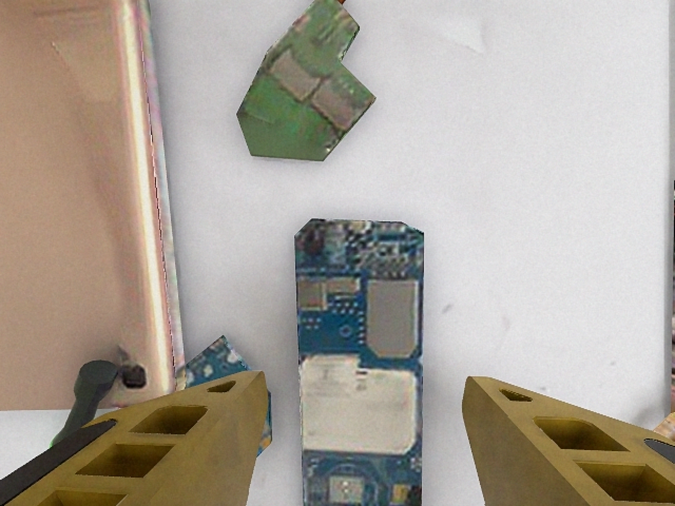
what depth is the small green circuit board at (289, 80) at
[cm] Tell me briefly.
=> I'd say 11.0 cm.
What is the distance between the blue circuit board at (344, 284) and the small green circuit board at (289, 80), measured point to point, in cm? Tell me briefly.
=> That's roughly 7.3 cm.
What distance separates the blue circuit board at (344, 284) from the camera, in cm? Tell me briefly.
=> 11.5 cm from the camera.
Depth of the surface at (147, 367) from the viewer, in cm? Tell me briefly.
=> Roughly 11.6 cm from the viewpoint.
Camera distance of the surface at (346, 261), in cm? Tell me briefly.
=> Somewhere near 11.4 cm.
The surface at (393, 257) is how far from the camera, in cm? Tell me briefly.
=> I'd say 11.2 cm.
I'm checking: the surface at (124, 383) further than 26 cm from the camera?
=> No
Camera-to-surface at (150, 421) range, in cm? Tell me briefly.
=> 6.5 cm.
